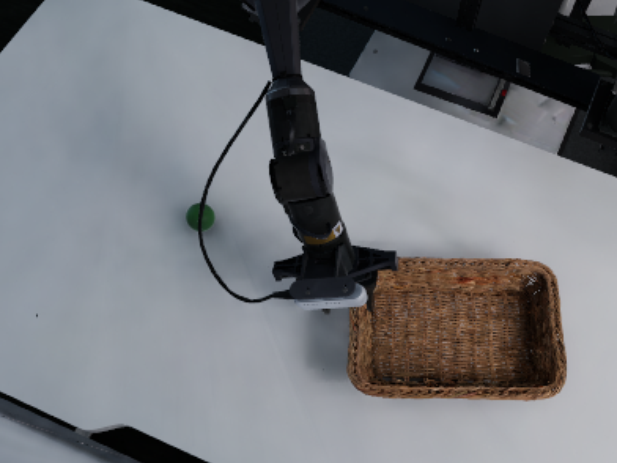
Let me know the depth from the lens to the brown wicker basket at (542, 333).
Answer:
~896mm
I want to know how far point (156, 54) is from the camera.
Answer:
~1197mm
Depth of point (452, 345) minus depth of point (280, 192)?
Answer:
~185mm
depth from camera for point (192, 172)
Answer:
~1089mm
